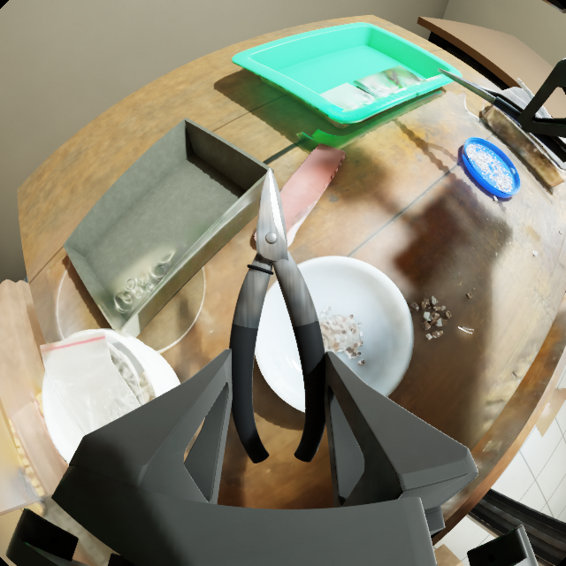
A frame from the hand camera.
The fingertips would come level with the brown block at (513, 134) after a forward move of 8.2 in.
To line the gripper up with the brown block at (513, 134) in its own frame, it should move 12.0 in to the right and 6.2 in up.
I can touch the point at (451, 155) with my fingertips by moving 7.2 in to the right, 4.1 in up and 7.3 in forward.
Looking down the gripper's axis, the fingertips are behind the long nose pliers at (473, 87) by 5.5 in.
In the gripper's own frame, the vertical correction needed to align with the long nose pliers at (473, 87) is 6.9 in up.
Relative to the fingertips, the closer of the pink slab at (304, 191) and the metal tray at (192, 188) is the pink slab.
